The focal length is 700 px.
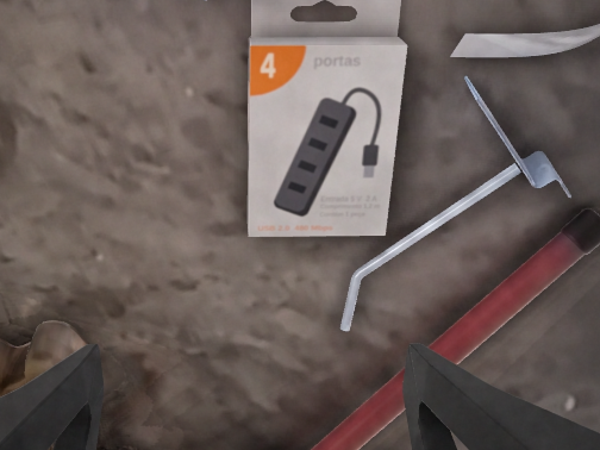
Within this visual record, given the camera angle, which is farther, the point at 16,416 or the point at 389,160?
the point at 389,160

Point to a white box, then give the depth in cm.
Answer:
(345, 175), 29.0 cm

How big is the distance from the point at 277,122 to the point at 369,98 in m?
0.036

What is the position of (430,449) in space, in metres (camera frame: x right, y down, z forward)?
(0.028, 0.048, 0.149)

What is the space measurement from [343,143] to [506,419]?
0.597ft

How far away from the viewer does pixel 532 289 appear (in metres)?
0.321

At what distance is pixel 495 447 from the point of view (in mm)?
113

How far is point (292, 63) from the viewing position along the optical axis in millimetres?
267

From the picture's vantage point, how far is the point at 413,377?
6.24 inches

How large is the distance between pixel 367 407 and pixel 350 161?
0.128 metres

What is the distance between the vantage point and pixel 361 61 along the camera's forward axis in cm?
27.0

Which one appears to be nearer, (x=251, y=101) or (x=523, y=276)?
(x=251, y=101)

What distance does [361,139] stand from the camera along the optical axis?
0.930ft

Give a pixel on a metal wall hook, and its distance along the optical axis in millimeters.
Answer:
(454,212), 306 millimeters

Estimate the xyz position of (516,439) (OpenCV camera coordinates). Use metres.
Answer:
(0.032, 0.032, 0.106)

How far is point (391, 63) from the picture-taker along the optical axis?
0.891 ft

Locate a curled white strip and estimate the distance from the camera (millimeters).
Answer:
[520, 45], 274 millimeters

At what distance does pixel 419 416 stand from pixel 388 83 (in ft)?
0.506

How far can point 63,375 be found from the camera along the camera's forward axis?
0.131m
